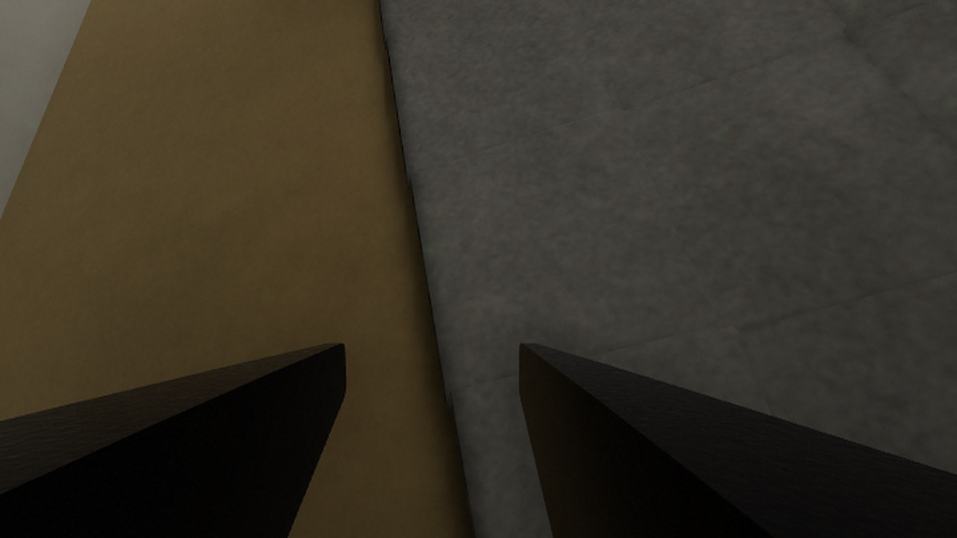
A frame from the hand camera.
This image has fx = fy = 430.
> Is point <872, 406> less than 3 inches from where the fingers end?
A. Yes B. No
B.
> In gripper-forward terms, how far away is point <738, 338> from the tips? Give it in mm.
19 millimetres.
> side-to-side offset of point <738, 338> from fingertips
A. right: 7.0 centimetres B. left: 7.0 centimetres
A.
